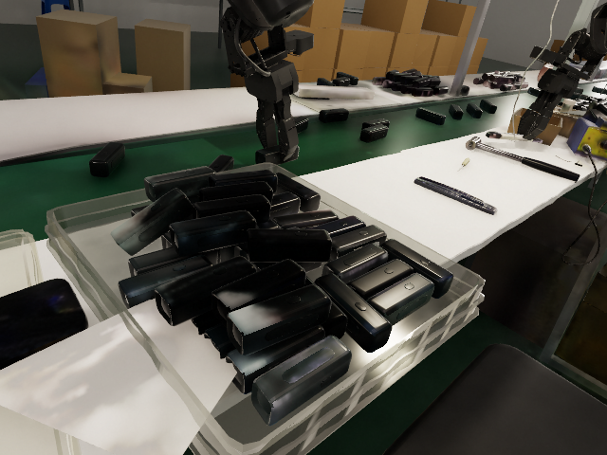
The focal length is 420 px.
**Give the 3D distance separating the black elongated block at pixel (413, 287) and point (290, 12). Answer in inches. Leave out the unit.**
15.5

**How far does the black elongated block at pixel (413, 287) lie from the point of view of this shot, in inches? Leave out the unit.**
18.7

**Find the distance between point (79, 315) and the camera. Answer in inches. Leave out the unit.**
15.4

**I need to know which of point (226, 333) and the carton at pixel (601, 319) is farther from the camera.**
carton at pixel (601, 319)

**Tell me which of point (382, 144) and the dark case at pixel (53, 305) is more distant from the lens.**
point (382, 144)

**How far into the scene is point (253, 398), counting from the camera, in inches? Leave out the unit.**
13.8

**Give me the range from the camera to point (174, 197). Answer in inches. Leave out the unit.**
19.7

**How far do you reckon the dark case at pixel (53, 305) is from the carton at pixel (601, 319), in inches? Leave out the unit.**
63.4

